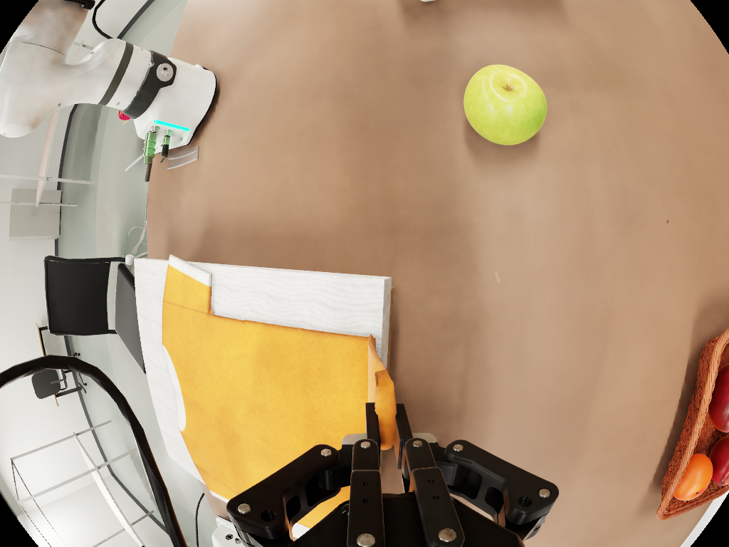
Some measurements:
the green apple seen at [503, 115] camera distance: 21.0 cm.
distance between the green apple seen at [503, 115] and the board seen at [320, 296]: 23.1 cm.
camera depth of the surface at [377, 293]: 23.5 cm.
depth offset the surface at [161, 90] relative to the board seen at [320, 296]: 7.2 cm.
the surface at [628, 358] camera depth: 23.0 cm.
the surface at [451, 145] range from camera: 29.4 cm.
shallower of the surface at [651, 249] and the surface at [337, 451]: The surface at [337, 451].
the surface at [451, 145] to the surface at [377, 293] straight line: 18.9 cm.
